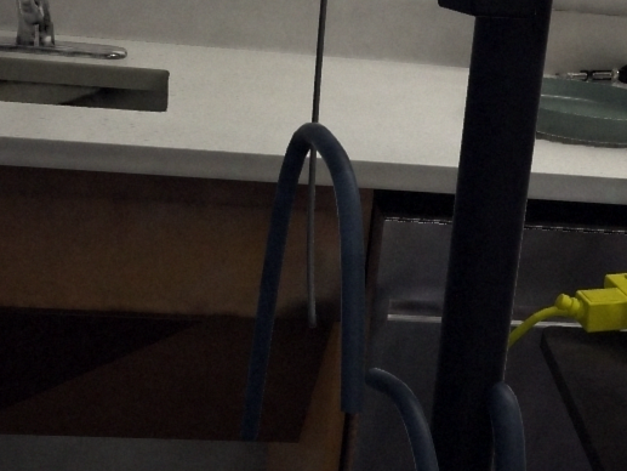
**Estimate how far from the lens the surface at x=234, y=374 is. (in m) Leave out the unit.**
1.44

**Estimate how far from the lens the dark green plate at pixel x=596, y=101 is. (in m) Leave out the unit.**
1.57

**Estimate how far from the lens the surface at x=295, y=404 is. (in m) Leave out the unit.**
1.51

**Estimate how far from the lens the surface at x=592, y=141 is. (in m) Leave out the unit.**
1.37

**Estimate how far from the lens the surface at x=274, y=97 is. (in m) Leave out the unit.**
1.45

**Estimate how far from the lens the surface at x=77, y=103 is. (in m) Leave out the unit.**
1.56

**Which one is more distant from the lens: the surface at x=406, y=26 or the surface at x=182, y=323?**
surface at x=406, y=26

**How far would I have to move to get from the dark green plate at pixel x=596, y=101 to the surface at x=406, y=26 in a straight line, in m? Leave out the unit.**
0.35

